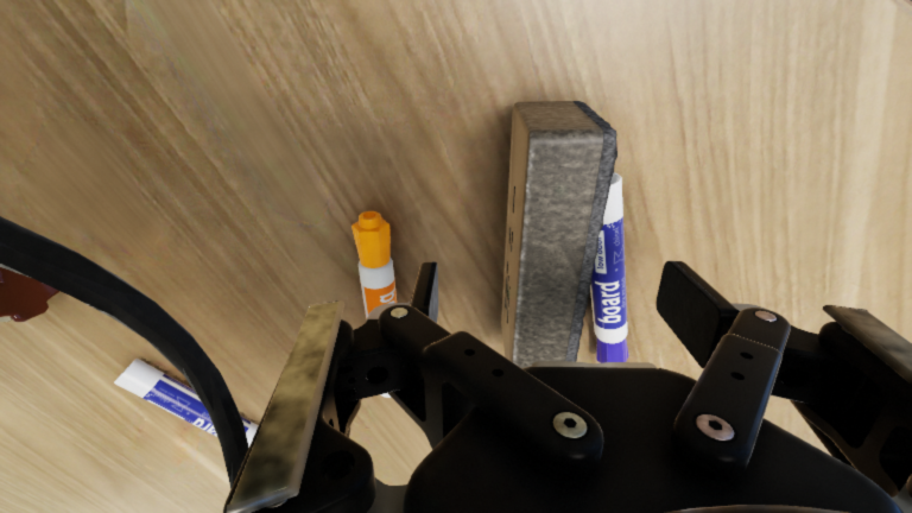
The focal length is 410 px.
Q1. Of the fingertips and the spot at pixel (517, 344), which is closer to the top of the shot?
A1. the fingertips

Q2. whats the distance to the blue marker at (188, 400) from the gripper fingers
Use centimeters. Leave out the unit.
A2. 24.5

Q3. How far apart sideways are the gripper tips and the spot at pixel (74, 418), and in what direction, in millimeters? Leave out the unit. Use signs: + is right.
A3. -314

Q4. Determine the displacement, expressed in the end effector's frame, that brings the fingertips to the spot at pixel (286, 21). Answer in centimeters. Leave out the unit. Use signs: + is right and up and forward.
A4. [-10.3, 9.3, 2.6]

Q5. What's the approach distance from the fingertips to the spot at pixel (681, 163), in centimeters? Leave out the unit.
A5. 3.6

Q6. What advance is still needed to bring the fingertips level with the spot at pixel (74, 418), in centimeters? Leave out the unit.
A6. 5.7

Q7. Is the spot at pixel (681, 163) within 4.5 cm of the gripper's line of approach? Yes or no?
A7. no

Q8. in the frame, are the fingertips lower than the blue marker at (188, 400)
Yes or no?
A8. no

